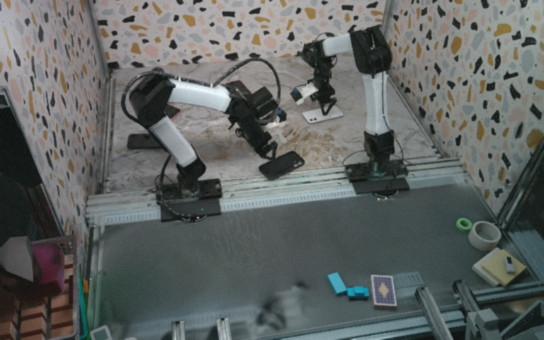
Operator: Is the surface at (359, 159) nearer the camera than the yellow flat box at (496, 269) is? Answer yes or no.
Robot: no
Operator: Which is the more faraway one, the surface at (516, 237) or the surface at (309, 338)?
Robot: the surface at (516, 237)
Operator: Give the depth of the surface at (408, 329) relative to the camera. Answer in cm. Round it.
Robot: 125 cm
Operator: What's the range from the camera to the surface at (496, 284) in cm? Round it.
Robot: 133 cm
